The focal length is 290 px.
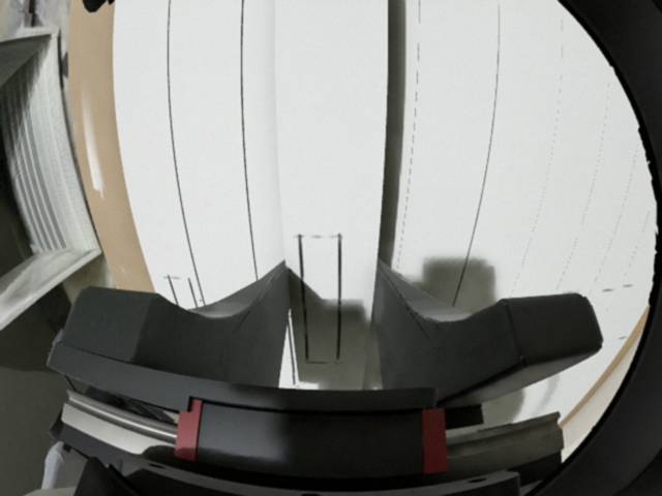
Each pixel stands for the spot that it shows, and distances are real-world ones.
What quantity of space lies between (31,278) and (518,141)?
1.940 meters

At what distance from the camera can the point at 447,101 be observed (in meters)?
0.121

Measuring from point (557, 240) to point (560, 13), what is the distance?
139mm

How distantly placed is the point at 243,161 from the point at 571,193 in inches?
7.57

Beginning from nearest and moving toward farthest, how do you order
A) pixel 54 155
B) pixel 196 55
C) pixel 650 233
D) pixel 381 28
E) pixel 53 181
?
pixel 381 28
pixel 196 55
pixel 650 233
pixel 54 155
pixel 53 181

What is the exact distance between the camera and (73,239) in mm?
1180

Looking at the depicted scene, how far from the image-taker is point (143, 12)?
0.100 m

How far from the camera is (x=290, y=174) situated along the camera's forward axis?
113mm

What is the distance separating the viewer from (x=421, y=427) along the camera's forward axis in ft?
0.090

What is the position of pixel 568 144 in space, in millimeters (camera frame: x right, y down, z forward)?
(135, -59, 121)

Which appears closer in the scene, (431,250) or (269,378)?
(269,378)

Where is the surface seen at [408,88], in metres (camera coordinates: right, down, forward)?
(0.036, -0.075, 0.119)

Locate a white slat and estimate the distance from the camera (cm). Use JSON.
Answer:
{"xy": [194, 76], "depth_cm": 12.0}

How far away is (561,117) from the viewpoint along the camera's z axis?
0.114 m

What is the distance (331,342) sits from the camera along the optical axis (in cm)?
15.7

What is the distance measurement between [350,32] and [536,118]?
0.107 metres

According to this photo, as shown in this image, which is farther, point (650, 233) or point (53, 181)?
point (53, 181)

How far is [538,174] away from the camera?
132 mm
